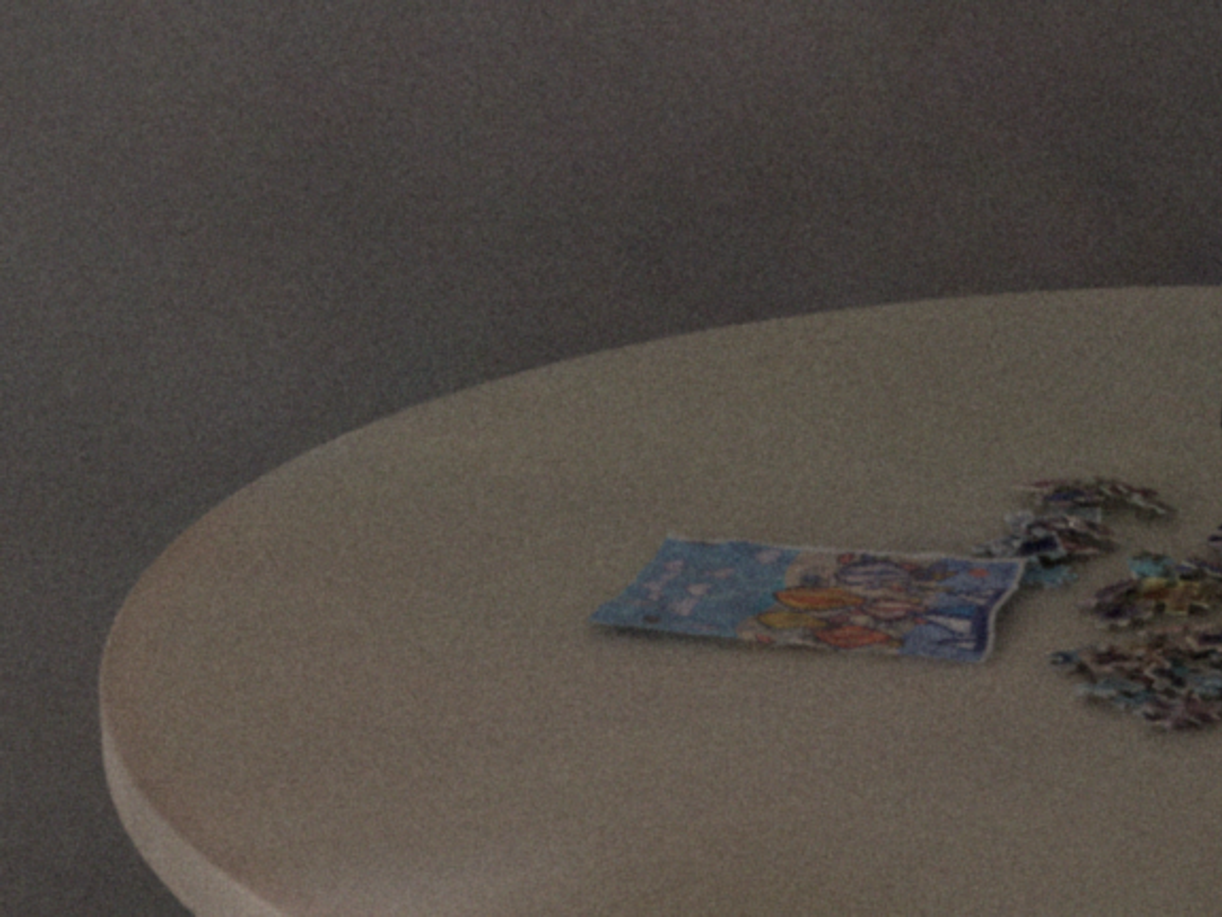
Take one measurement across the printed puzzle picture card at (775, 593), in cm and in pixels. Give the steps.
True span ~ 12.8 cm
Edge pixels: (630, 583), (996, 610)
Span in pixels = sqrt((996 - 630)**2 + (610 - 583)**2) = 367 px
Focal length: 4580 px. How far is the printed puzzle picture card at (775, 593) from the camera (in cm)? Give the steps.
Distance from the camera = focal length * true span / span in pixels = 4580 * 12.8 / 367 = 159.7 cm
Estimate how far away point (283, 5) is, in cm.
196.9
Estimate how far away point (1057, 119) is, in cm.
211.2
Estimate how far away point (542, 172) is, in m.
2.031
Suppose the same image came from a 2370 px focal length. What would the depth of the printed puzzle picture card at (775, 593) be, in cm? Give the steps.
Distance from the camera = focal length * true span / span in pixels = 2370 * 12.8 / 367 = 82.7 cm
